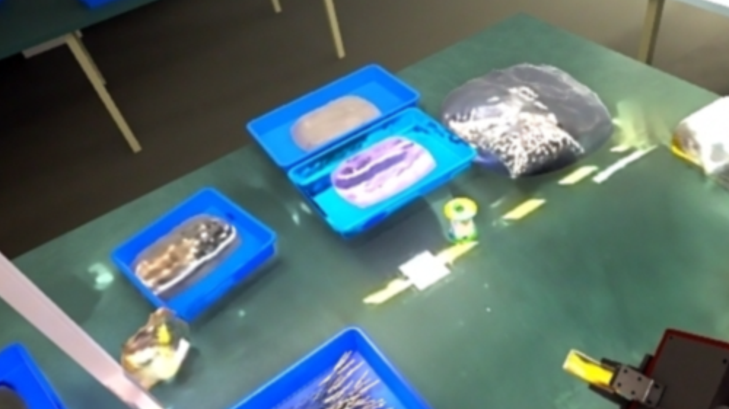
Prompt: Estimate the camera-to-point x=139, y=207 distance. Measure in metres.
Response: 1.52

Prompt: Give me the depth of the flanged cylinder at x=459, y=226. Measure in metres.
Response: 1.18

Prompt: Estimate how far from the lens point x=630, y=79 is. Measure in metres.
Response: 1.53

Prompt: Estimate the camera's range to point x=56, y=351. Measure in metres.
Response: 1.21

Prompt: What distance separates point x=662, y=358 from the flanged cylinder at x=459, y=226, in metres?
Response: 0.64

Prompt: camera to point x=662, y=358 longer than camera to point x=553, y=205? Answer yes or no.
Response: No.

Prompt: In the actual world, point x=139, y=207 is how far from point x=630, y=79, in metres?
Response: 1.42

